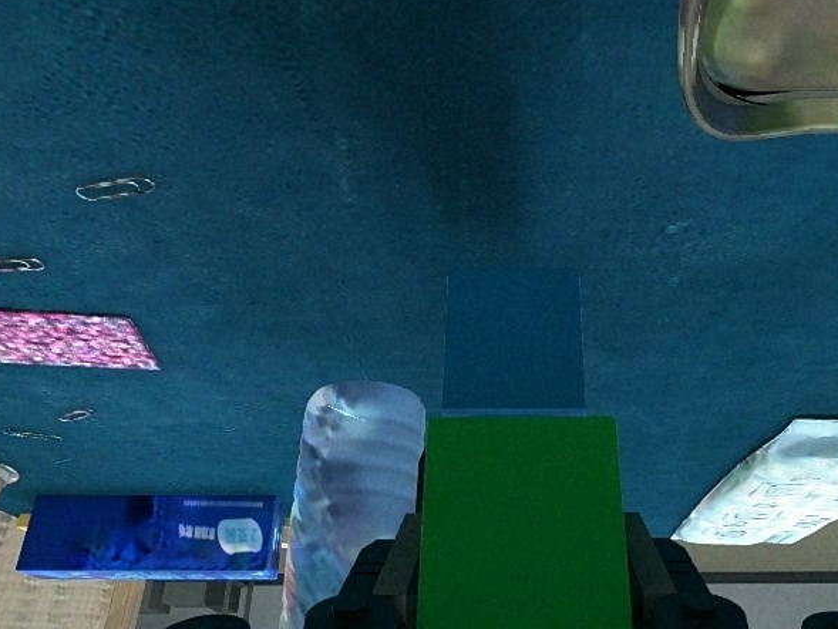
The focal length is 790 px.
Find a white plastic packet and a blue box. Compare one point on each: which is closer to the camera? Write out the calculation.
White plastic packet: at (831, 471), depth ≈ 51.0 cm
Blue box: at (239, 548), depth ≈ 59.0 cm
Comparison: 51.0 < 59.0
Closer to the camera: white plastic packet
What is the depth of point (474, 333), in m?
0.174
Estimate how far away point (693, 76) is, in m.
0.106
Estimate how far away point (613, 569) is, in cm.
11.5
